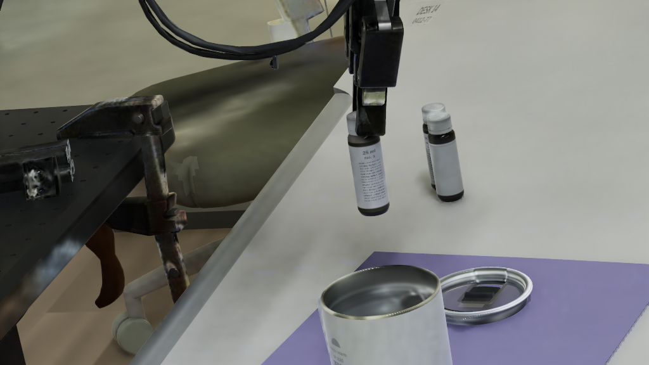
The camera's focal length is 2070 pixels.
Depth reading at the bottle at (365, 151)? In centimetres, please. 153
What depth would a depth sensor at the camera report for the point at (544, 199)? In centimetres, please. 180
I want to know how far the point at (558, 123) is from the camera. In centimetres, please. 197
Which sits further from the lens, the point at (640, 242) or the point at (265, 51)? point at (640, 242)
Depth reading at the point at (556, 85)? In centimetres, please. 207
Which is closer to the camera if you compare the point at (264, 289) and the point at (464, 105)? point at (264, 289)
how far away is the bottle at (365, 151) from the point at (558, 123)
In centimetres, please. 48
